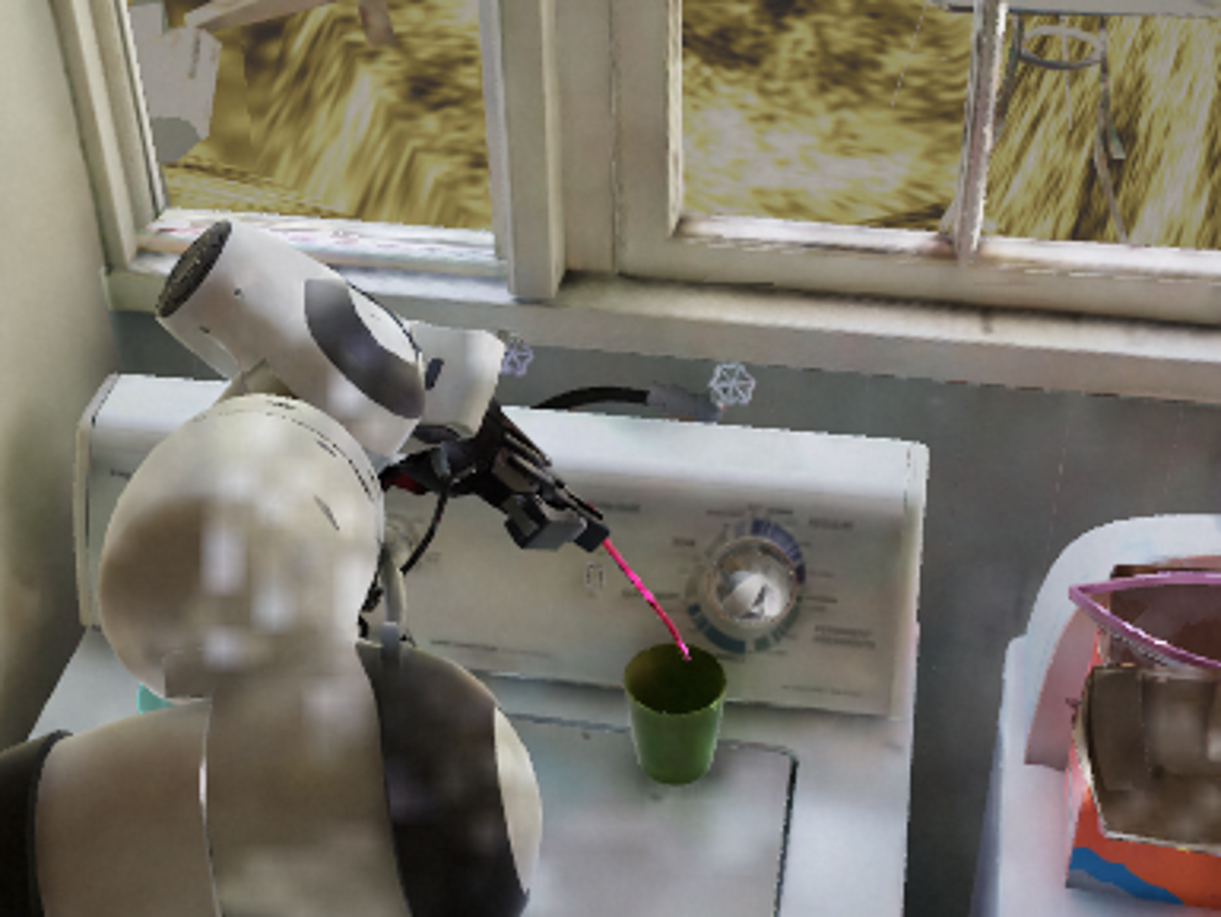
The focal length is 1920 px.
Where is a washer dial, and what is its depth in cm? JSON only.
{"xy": [737, 579], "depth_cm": 144.0}
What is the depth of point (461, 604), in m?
1.507
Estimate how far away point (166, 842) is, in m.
0.662
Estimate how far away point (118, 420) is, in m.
1.544
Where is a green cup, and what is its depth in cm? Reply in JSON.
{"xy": [683, 744], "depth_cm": 140.1}
